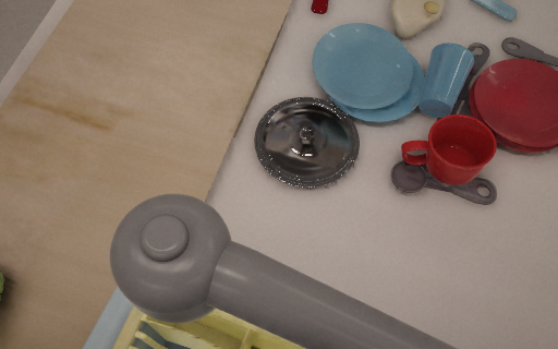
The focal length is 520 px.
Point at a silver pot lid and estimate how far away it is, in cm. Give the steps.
Pixel: (317, 157)
Edges: (254, 142), (359, 142)
Size in pixels = 359 - 254 = 105 px
True size ≈ 9.7 cm
Depth = focal length * true size / size in pixels = 520 * 9.7 / 105 = 48.0 cm
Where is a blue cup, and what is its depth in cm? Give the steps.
Pixel: (451, 60)
Edges: (426, 114), (458, 44)
Size in pixels = sqrt((458 - 426)^2 + (114 - 44)^2) = 77 px
True size ≈ 7.0 cm
Depth = focal length * true size / size in pixels = 520 * 7.0 / 77 = 47.3 cm
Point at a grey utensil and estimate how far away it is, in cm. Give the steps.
Pixel: (407, 181)
Edges: (391, 173), (496, 197)
Size in pixels = sqrt((496 - 391)^2 + (197 - 173)^2) = 108 px
True size ≈ 9.4 cm
Depth = focal length * true size / size in pixels = 520 * 9.4 / 108 = 45.3 cm
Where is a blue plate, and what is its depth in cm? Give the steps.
Pixel: (380, 61)
Edges: (313, 66), (413, 66)
Size in pixels = 413 - 313 = 100 px
True size ≈ 9.9 cm
Depth = focal length * true size / size in pixels = 520 * 9.9 / 100 = 51.5 cm
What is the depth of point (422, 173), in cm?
46.9
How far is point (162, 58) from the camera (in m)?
0.517
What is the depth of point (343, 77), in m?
0.512
